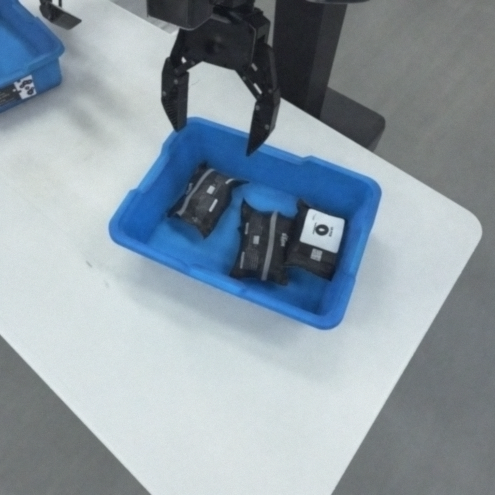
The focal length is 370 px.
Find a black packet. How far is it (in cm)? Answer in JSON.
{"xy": [199, 212], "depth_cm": 54.7}
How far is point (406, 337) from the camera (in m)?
0.504
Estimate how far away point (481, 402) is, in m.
1.177
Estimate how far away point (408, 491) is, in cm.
106.1
